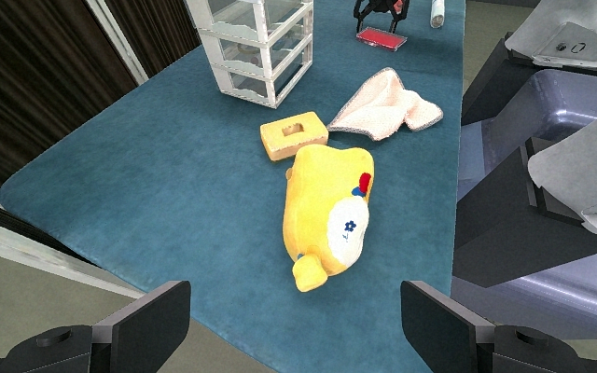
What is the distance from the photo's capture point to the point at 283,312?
266 millimetres

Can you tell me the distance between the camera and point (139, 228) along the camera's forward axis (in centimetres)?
32.7

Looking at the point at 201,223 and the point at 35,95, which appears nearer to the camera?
the point at 201,223

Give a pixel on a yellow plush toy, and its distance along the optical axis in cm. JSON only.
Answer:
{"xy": [326, 220], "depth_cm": 23.1}

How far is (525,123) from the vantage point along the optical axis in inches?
20.12

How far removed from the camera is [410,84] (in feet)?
1.77

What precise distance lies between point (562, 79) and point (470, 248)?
42.1 centimetres

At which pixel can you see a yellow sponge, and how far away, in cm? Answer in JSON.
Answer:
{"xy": [300, 127], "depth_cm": 41.2}

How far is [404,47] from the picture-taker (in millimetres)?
651

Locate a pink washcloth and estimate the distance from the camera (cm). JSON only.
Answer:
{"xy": [365, 108], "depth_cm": 44.3}

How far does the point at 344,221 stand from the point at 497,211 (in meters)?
0.38

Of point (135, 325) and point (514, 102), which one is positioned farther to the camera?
point (514, 102)

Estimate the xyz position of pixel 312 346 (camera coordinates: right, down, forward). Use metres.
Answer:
(0.015, 0.174, 0.247)

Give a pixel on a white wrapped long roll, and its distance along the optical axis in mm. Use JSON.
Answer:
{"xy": [434, 21], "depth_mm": 702}

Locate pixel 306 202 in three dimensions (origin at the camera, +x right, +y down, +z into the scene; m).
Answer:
(0.009, 0.018, 0.254)

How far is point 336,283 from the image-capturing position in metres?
0.28

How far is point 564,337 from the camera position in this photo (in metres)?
0.67

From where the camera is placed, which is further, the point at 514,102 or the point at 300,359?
the point at 514,102

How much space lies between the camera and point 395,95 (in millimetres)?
489

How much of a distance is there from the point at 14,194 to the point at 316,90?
570 millimetres

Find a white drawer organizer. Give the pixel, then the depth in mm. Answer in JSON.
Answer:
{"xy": [263, 74], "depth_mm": 431}

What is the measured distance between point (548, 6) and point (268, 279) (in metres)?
0.88
